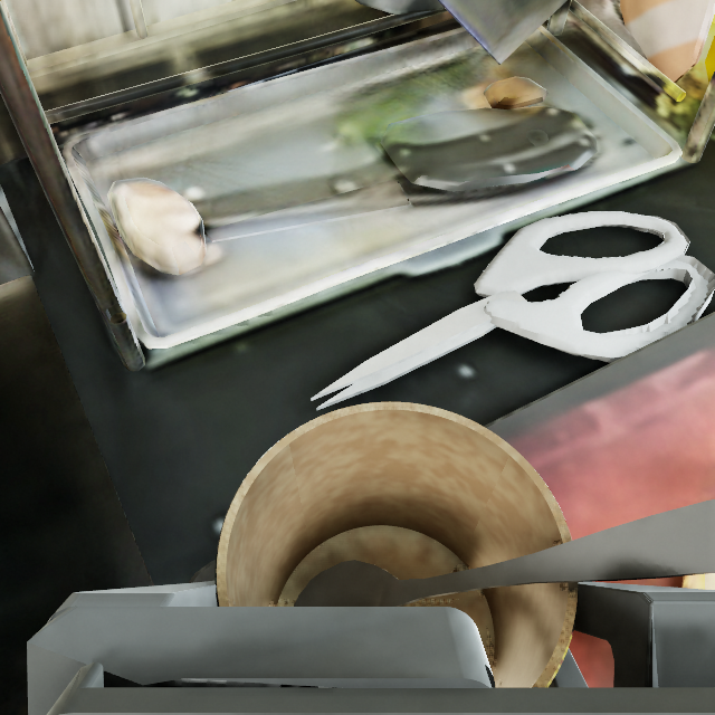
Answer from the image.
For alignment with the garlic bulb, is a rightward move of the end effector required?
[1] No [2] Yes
[1] No
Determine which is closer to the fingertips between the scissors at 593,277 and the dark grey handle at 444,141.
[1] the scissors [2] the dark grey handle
[1] the scissors
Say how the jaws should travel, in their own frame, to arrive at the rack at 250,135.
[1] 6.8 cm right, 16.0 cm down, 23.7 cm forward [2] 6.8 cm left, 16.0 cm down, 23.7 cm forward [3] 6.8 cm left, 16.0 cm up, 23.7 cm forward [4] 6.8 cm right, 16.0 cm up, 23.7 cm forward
[3] 6.8 cm left, 16.0 cm up, 23.7 cm forward
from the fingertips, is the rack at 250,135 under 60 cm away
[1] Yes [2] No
[1] Yes
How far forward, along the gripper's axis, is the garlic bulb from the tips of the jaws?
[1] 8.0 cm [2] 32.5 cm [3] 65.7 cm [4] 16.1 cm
[4] 16.1 cm
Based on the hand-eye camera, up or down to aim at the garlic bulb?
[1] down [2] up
[2] up
